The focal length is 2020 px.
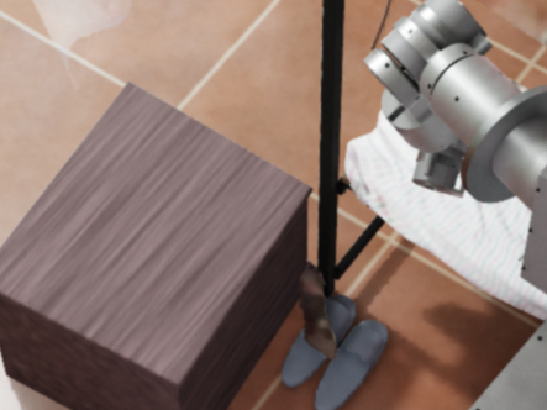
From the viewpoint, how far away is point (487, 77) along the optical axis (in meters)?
3.114

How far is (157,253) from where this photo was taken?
4013 millimetres

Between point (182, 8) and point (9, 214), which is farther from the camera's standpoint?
point (182, 8)

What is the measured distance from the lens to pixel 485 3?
4.881 metres

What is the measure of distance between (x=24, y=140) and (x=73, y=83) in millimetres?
193

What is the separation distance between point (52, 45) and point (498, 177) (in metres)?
1.968

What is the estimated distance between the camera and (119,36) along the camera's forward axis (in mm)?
4833

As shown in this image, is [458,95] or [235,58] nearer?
[458,95]

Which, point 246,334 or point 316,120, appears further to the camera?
point 316,120

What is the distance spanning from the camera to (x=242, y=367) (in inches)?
167.15

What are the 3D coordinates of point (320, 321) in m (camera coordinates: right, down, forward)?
(0.099, 0.247, 4.277)

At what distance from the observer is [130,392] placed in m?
4.032

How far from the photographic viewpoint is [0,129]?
4687 millimetres

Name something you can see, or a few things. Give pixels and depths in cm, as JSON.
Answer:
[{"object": "blue-grey slipper", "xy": [332, 395], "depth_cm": 427.6}]

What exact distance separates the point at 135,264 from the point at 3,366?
514mm

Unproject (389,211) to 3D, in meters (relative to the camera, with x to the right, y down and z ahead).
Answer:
(0.230, 0.013, 4.011)

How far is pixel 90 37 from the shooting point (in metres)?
4.832

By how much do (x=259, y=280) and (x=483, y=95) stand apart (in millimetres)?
1100
